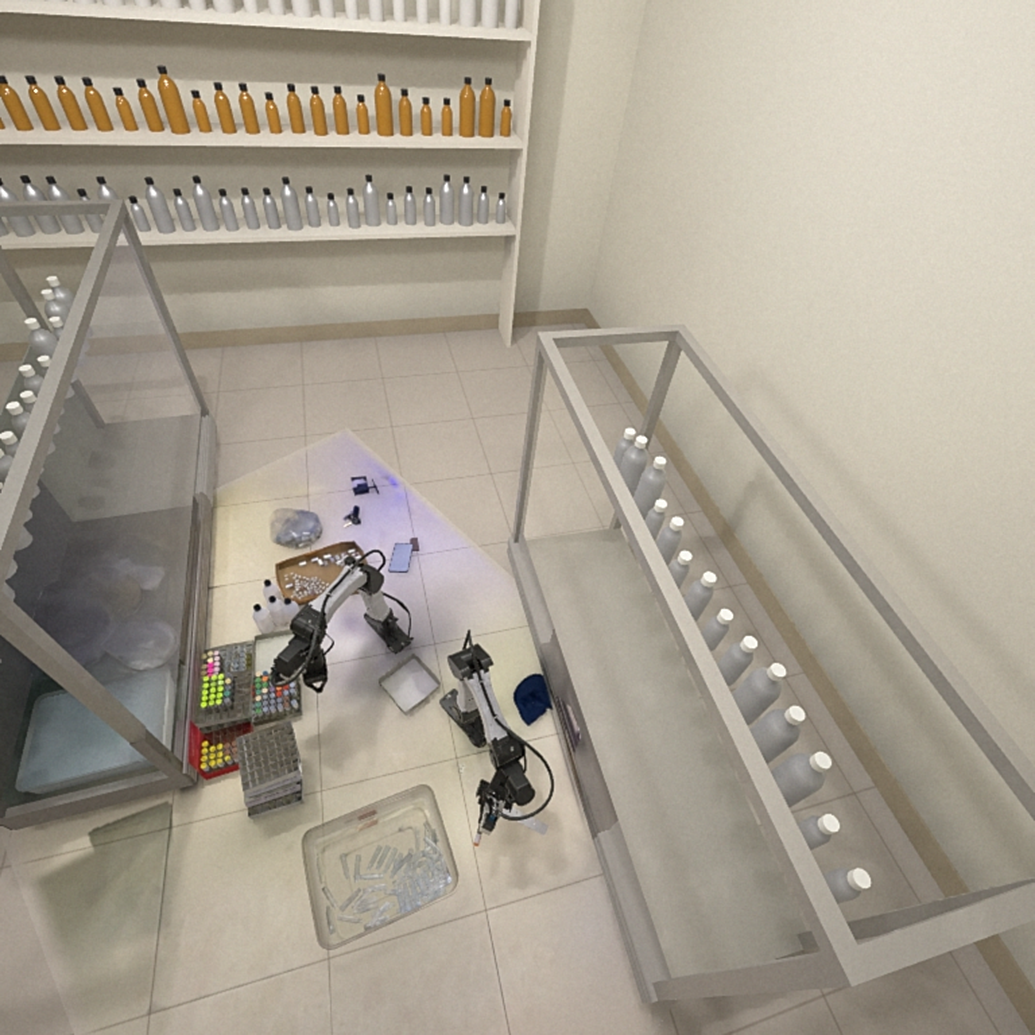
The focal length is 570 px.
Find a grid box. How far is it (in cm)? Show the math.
Position in the image: (258, 748)
Endpoints: (258, 730), (275, 782)
Apparent size = √((275 - 258)² + (782 - 730)²) = 55 px
Real size ≈ 15.6 cm
Distance = focal length · real size / apparent size = 570 · 15.6 / 55 = 161.7 cm
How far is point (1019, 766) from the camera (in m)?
0.855
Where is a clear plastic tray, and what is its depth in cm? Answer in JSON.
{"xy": [342, 833], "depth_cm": 161.0}
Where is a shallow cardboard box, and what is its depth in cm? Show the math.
Position in the image: (419, 689)
Endpoints: (390, 698), (428, 667)
Apparent size = √((428 - 390)² + (698 - 667)²) = 49 px
Real size ≈ 15.6 cm
Distance = focal length · real size / apparent size = 570 · 15.6 / 49 = 181.5 cm
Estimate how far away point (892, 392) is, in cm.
157.6
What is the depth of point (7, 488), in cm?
103.8
